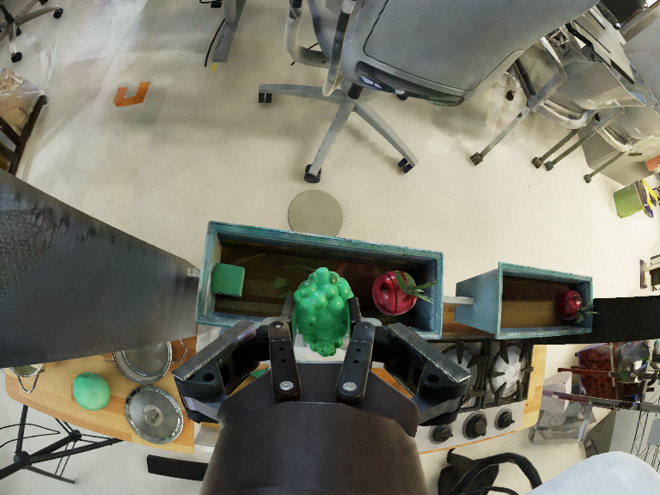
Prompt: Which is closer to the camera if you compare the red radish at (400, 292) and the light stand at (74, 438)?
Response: red radish

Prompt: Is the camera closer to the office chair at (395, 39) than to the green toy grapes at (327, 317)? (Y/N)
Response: N

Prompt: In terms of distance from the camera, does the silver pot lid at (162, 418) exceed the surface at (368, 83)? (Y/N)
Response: N

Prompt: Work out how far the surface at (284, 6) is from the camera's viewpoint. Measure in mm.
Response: 1287

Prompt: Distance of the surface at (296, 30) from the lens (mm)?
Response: 646

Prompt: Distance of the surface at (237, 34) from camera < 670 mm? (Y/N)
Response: N

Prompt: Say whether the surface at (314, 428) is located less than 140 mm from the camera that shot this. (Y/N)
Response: Y

